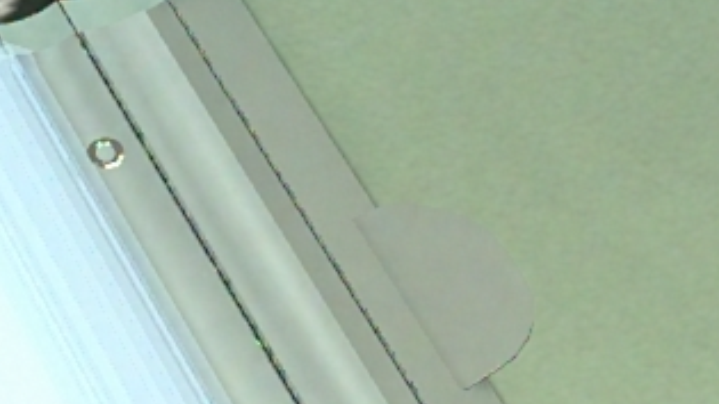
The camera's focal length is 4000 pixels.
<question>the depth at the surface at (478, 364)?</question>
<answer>roughly 33.7 cm</answer>
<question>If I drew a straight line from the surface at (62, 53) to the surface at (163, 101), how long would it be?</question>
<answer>roughly 1.2 cm</answer>
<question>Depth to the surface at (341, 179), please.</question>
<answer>roughly 35.5 cm</answer>
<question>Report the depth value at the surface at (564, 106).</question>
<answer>roughly 36.0 cm</answer>
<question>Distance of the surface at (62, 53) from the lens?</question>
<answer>roughly 37.1 cm</answer>
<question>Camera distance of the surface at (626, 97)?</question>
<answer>roughly 36.0 cm</answer>
